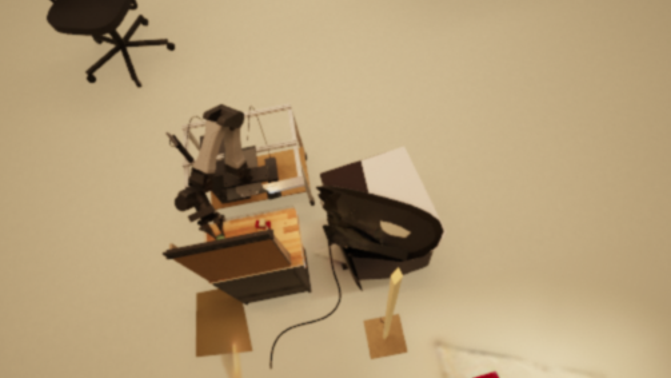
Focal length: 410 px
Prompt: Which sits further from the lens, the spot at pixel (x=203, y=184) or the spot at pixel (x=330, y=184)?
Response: The spot at pixel (x=330, y=184)

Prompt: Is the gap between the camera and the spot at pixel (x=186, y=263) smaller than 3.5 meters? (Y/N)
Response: Y

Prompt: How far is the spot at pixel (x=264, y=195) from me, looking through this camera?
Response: 2.20 meters

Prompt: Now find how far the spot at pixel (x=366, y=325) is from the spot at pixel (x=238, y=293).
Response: 0.64 meters

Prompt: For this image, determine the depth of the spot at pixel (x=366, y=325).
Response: 2.02 meters

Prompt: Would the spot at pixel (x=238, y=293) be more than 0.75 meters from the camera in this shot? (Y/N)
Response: Y

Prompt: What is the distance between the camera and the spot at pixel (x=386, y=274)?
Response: 2.06 meters

